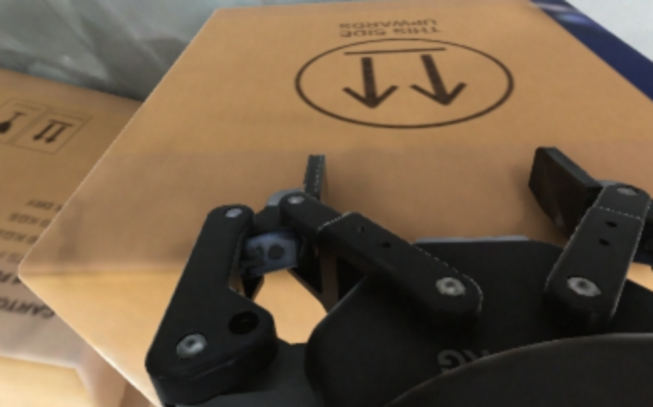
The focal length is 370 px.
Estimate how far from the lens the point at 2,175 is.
34.4 cm

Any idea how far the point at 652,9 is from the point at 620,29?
3.1 cm

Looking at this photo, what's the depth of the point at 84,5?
40.0 cm

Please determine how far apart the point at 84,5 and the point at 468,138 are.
43.5 cm

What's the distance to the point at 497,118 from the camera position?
19.6 cm

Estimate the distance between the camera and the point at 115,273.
14.4 cm

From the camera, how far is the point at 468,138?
18.5 cm

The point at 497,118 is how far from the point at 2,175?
41.1 cm

